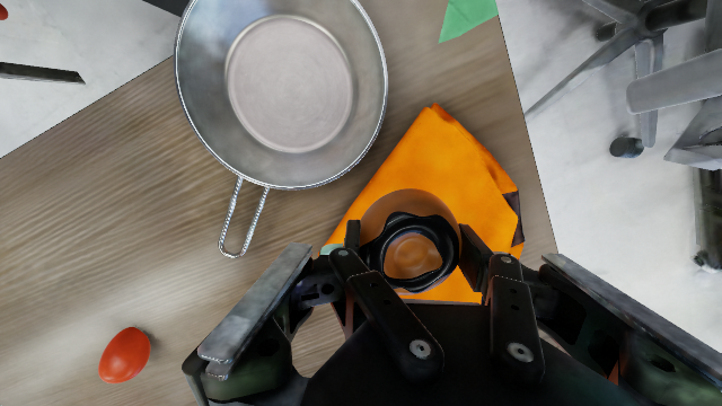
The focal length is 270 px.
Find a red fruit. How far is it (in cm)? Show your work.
Pixel: (128, 361)
Opposite edges: (108, 342), (139, 373)
Apparent span = sqrt((139 - 108)^2 + (373 - 342)^2) = 44 px
True span: about 4.0 cm
Distance from the camera = focal length * true span / apparent span = 270 * 4.0 / 44 = 24.5 cm
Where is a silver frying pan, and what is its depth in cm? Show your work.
Pixel: (275, 95)
Opposite edges: (195, 134), (387, 82)
Apparent span = sqrt((387 - 195)^2 + (134 - 82)^2) = 199 px
True span: about 13.5 cm
Distance from the camera = focal length * true span / apparent span = 270 * 13.5 / 199 = 18.3 cm
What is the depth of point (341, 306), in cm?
12.2
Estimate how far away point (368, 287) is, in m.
0.092
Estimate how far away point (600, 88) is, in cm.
82.0
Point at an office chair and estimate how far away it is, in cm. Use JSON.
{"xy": [631, 19], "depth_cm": 63.4}
